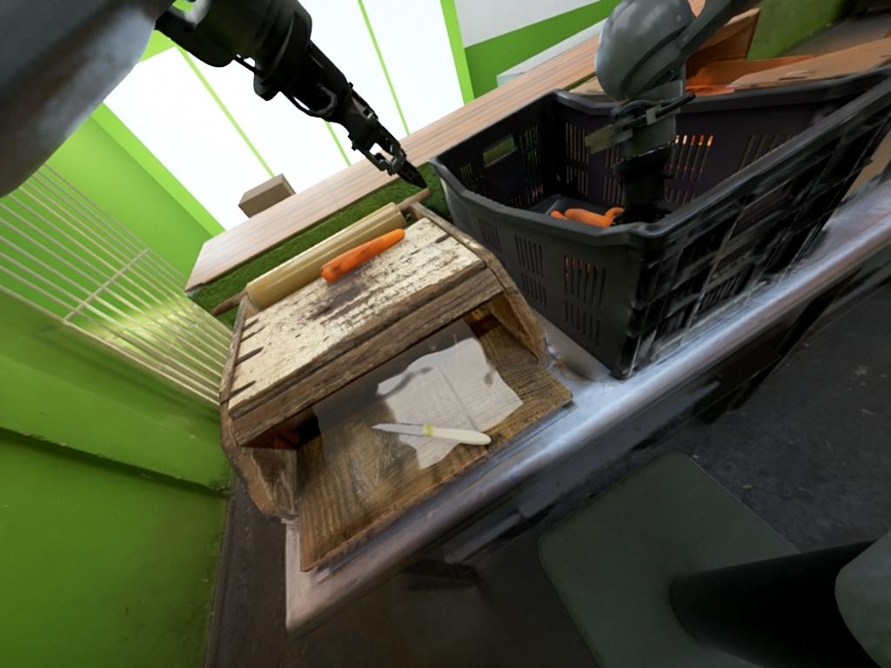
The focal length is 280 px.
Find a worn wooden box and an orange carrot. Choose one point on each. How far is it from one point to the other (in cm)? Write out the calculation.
Worn wooden box: pixel (313, 331), depth ~ 47.9 cm
Orange carrot: pixel (391, 239), depth ~ 57.4 cm
Offset across the image ~ 22.1 cm
Depth offset = 57.4 - 47.9 = 9.5 cm
Total distance = sqrt(offset across the image**2 + depth offset**2) = sqrt(22.1**2 + 9.5**2) = 24.1 cm
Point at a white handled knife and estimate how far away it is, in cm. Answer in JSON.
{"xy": [406, 429], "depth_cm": 46.0}
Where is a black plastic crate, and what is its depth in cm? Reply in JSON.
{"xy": [636, 320], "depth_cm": 35.8}
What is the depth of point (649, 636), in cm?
68.2
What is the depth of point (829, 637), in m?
0.269
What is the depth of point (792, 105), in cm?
37.8
